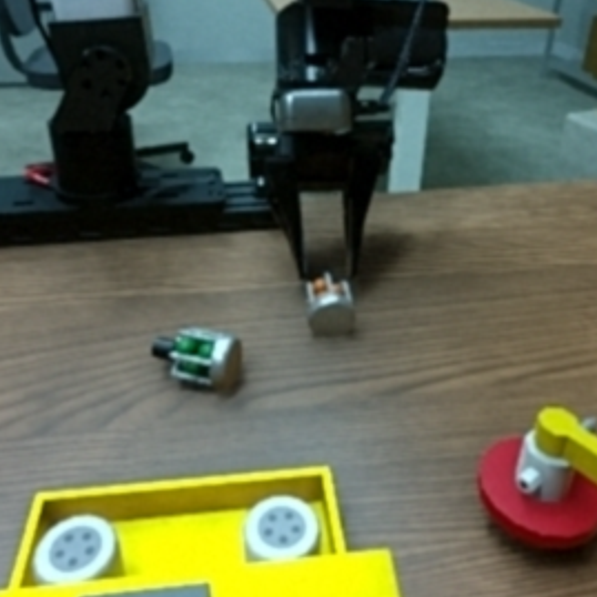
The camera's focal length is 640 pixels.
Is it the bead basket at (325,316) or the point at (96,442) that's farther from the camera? The bead basket at (325,316) sits farther back.
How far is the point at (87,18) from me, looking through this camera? 411 millimetres, roughly.
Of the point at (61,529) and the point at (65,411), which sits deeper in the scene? That's the point at (65,411).
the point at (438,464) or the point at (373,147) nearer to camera Pretty sure it's the point at (438,464).
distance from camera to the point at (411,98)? It's roughly 1525 millimetres from the lens.
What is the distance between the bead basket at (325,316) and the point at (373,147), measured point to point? Roughly 120 millimetres in a straight line.
